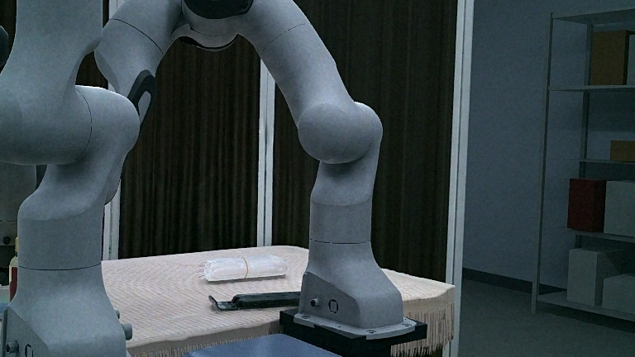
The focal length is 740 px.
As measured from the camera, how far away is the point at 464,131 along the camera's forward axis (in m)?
2.28

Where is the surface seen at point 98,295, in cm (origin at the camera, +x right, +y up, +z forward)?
(-29.6, -15.9, 100.0)

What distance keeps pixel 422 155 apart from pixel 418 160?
0.02 m

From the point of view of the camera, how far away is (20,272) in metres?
0.99

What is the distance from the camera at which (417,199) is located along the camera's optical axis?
2304 mm

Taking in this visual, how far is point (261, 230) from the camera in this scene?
2239 millimetres

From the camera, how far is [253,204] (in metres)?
2.24

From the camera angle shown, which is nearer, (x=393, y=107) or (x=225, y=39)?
(x=225, y=39)

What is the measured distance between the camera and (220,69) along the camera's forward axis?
221.6cm

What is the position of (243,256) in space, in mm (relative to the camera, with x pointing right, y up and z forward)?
(-200, -211, 1998)

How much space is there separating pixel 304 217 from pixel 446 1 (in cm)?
79.6

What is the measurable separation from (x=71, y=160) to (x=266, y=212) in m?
1.25

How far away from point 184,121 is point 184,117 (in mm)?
13

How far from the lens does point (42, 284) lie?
38.20 inches

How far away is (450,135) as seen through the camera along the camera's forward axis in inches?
90.75

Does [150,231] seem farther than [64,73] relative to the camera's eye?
Yes

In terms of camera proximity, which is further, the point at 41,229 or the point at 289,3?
the point at 289,3
